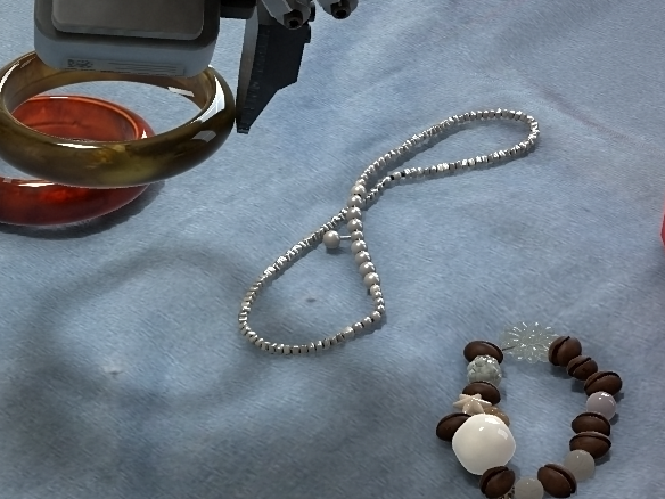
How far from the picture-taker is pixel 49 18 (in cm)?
46.4

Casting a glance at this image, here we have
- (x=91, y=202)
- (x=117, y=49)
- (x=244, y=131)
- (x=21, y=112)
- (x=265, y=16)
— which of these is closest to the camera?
(x=117, y=49)

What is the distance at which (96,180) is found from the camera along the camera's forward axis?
589mm

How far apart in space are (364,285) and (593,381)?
0.270 feet

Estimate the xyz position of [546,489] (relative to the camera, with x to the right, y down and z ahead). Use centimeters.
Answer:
(6.0, 6.8, 59.3)

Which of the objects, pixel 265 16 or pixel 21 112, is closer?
pixel 265 16

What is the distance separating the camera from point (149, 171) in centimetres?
59.1

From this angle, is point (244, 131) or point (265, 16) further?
point (244, 131)

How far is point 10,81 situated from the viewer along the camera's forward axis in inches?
24.54

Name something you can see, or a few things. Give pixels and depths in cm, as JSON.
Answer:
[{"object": "brown beaded bracelet", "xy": [487, 448], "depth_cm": 59.1}, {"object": "glossy brown bangle", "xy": [111, 164], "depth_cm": 58.7}, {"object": "silver beaded necklace", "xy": [364, 198], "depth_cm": 71.1}]

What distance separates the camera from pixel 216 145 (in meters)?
0.606

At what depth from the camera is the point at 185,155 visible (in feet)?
1.955

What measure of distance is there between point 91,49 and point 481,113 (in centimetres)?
31.2

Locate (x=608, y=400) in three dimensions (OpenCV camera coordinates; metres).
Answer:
(0.082, 0.045, 0.620)

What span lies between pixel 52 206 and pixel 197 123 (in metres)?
0.104

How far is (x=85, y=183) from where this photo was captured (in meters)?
0.591

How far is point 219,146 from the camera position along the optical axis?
60.8 centimetres

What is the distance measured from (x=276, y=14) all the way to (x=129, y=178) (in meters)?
0.070
